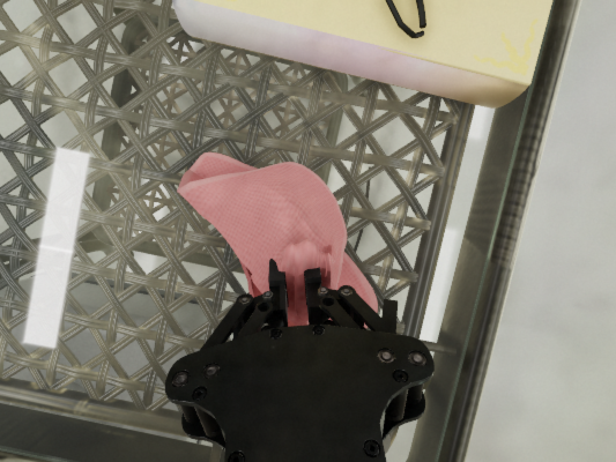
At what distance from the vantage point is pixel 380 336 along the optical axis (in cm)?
12.4

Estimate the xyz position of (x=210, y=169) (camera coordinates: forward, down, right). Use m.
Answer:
(0.242, -0.045, -0.070)

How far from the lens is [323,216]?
0.20 metres

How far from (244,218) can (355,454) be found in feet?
0.44

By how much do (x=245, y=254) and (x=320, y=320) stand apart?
65 mm

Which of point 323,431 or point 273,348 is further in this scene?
point 273,348

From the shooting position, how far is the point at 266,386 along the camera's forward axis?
0.11 m

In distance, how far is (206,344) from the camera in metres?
0.13

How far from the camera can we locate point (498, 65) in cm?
21.1

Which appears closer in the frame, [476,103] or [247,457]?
[247,457]

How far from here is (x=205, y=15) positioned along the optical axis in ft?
0.68

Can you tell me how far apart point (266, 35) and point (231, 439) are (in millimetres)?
219

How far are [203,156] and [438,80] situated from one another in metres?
0.17

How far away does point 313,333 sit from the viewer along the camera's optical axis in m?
0.13

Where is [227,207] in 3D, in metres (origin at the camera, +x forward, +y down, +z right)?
(0.203, -0.014, -0.049)

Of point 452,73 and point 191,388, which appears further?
point 452,73

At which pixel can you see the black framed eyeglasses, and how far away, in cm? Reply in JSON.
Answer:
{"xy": [413, 35], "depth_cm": 20.2}

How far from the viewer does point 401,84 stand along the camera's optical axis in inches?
9.53
